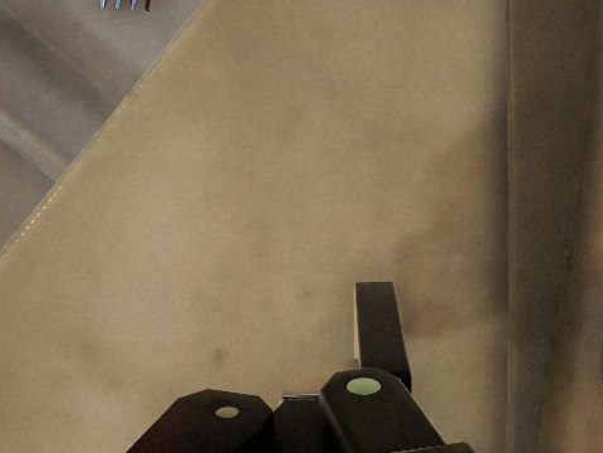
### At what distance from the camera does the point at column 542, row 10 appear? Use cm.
I'd estimate 15.8 centimeters.

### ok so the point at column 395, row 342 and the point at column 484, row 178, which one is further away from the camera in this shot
The point at column 484, row 178, I'd say.

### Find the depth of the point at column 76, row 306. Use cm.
I'd estimate 18.3 centimeters.

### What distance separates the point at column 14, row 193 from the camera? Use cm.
It's 34.5 centimeters away.

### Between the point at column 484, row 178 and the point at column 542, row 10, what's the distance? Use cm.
Close to 3.3 centimeters.

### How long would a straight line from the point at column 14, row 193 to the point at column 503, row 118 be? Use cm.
Somewhere around 23.0 centimeters.

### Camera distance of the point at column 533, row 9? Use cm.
It's roughly 15.8 centimeters from the lens.

